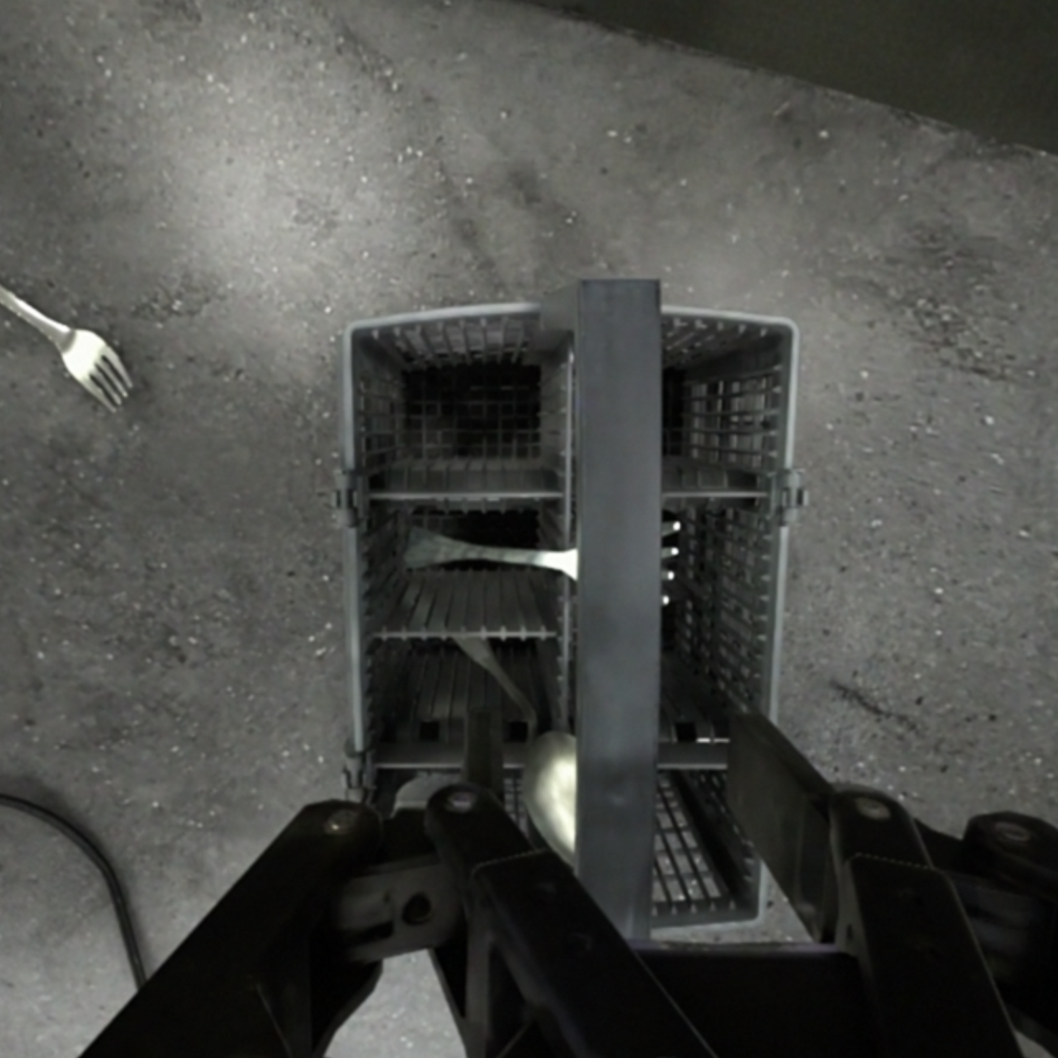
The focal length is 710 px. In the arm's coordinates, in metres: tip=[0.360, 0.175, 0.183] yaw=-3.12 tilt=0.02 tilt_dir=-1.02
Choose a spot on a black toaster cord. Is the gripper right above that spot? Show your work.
Black toaster cord: pixel (136, 971)
Where the gripper would land: (543, 567)
Error right in the image ≈ -0.217 m
Error up in the image ≈ -0.226 m
Image right, in the arm's axes = (cos(yaw), sin(yaw)) = (cos(-3.12), sin(-3.12)) = (-1.000, -0.022)
Image up, in the arm's axes = (-sin(yaw), cos(yaw)) = (0.022, -1.000)
Move = error right * image right + error up * image up = -0.217 * (-1.000, -0.022) + (-0.226) * (0.022, -1.000) = (0.212, 0.231) m
Goal = tip + move = (0.360, 0.175) + (0.212, 0.231) = (0.572, 0.406) m
Distance to move = sqrt(0.212^2 + 0.231^2) = 0.314 m
Lined up (within 0.02 m)? 0.314 >= 0.02, so no
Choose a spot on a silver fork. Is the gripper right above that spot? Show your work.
Silver fork: pixel (81, 342)
Where the gripper would land: (543, 567)
Error right in the image ≈ -0.226 m
Error up in the image ≈ 0.109 m
Image right, in the arm's axes = (cos(yaw), sin(yaw)) = (cos(-3.12), sin(-3.12)) = (-1.000, -0.022)
Image up, in the arm's axes = (-sin(yaw), cos(yaw)) = (0.022, -1.000)
Move = error right * image right + error up * image up = -0.226 * (-1.000, -0.022) + 0.109 * (0.022, -1.000) = (0.228, -0.104) m
Goal = tip + move = (0.360, 0.175) + (0.228, -0.104) = (0.588, 0.071) m
Distance to move = sqrt(0.228^2 + (-0.104)^2) = 0.251 m
Lined up (within 0.02 m)? 0.251 >= 0.02, so no
